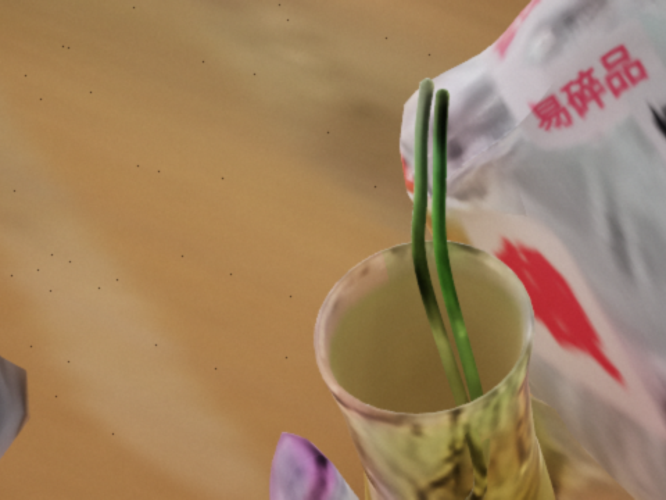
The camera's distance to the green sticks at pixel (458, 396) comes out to 52.5 centimeters.
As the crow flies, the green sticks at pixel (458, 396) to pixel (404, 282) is 4.7 centimeters.
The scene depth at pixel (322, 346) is 53.1 centimeters.
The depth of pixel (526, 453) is 56.1 centimeters.
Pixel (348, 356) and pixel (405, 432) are 4.4 centimeters apart.
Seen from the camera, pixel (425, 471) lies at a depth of 53.9 centimeters.
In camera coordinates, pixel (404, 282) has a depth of 55.6 centimeters.
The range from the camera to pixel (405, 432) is 51.9 centimeters.
